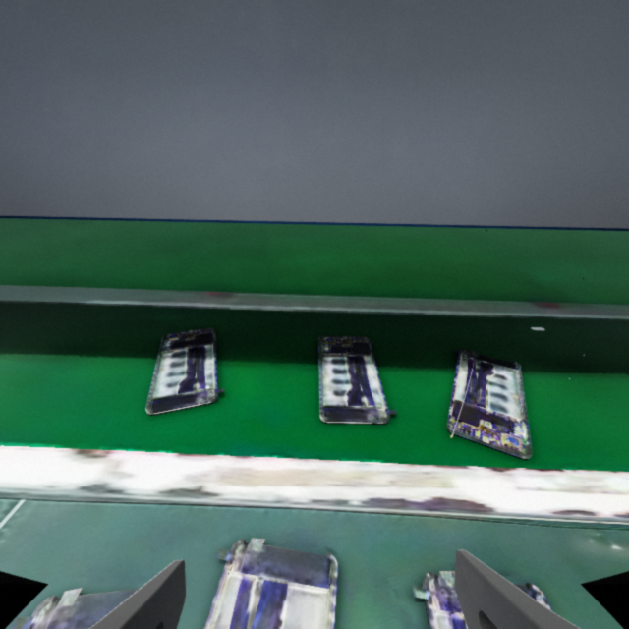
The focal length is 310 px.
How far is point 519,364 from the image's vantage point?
408mm

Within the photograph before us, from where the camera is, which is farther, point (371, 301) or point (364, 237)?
point (364, 237)

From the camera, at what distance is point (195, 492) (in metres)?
0.254

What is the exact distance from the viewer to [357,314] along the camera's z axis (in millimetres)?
544

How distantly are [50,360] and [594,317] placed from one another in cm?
85.6

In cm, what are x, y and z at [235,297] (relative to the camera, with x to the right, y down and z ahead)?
(-15.3, -3.3, 58.9)

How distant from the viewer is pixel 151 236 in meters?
0.995

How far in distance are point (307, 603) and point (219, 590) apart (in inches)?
2.20

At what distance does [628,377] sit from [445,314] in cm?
24.2

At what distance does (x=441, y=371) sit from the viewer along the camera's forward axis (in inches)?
15.88

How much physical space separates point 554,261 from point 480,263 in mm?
211

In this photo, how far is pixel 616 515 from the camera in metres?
0.242

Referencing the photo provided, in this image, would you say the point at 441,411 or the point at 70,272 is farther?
the point at 70,272

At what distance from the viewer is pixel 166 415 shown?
333 millimetres

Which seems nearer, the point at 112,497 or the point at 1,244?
the point at 112,497

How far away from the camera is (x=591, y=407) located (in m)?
0.350

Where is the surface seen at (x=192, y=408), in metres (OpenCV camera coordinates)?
(-0.137, 0.105, 0.342)
